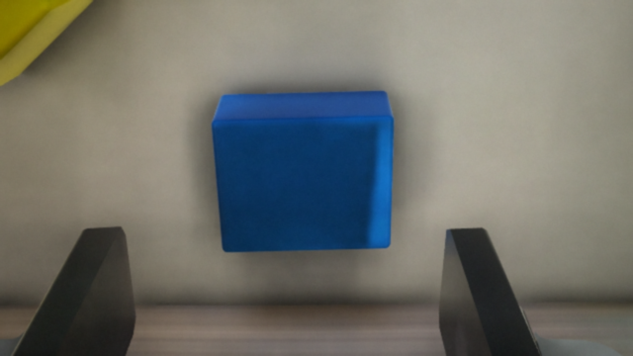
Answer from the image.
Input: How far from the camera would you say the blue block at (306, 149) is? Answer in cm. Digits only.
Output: 13.9
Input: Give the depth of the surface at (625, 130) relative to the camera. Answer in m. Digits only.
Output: 0.155
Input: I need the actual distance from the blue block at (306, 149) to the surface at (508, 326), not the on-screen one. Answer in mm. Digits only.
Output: 56
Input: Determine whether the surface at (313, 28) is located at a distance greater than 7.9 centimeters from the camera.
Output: yes
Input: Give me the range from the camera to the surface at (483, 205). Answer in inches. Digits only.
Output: 6.4
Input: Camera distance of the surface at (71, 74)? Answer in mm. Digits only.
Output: 148
